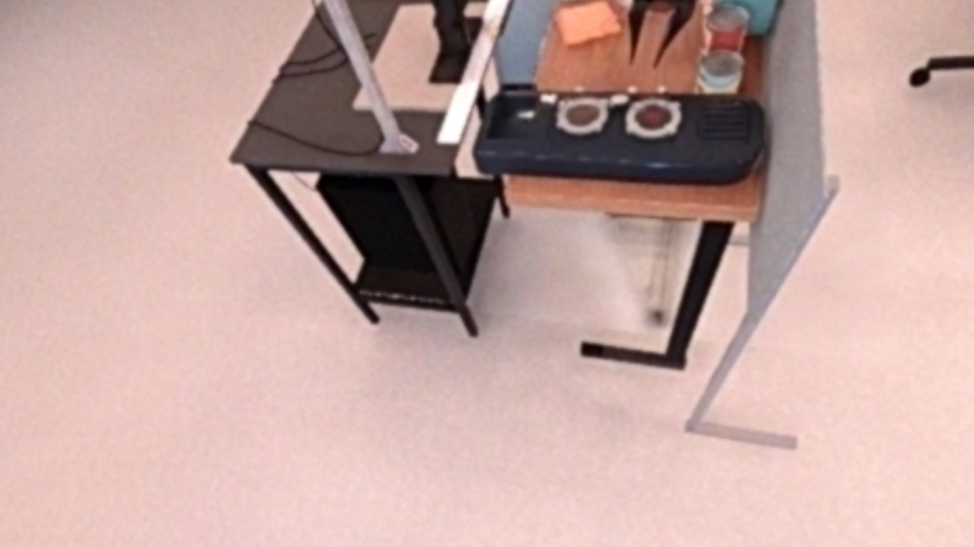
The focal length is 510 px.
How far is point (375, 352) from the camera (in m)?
1.601
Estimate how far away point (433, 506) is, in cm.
135.9
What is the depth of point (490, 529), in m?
1.309
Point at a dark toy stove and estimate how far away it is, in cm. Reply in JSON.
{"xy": [515, 125], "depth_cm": 90.2}
